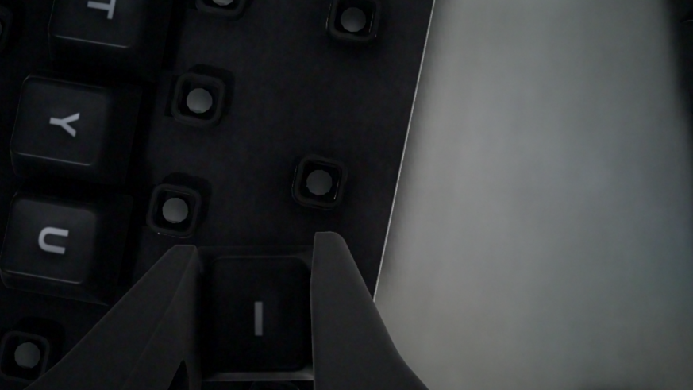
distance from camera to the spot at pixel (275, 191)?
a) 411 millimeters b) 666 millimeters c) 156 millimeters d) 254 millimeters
c) 156 millimeters
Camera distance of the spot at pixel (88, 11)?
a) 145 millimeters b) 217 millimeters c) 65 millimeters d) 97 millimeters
a) 145 millimeters
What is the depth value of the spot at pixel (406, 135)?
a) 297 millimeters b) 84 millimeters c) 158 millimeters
c) 158 millimeters
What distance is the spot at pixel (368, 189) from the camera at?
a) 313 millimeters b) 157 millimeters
b) 157 millimeters
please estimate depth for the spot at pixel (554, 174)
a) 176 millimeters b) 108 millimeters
a) 176 millimeters
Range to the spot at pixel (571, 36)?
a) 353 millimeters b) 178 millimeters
b) 178 millimeters
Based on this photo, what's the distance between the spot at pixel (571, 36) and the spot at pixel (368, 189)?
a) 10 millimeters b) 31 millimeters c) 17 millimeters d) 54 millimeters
d) 54 millimeters
